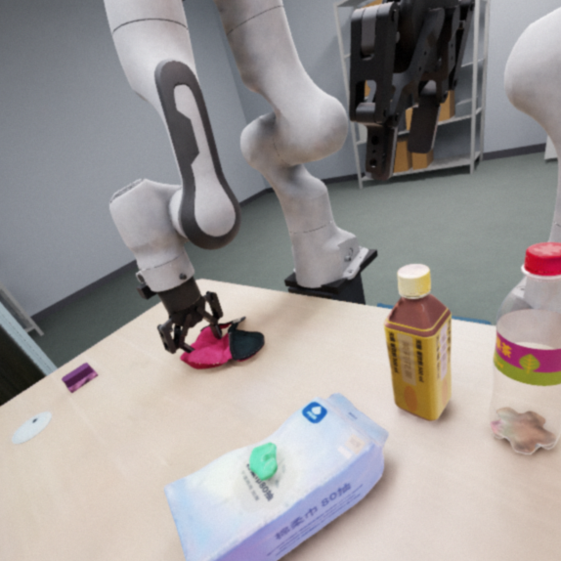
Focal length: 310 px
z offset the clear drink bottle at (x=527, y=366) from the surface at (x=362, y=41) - 8cm
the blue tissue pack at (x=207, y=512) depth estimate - 29cm
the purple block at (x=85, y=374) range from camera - 69cm
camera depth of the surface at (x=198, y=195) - 47cm
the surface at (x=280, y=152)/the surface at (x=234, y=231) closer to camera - the surface at (x=234, y=231)
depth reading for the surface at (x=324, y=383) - 50cm
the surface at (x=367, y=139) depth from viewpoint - 25cm
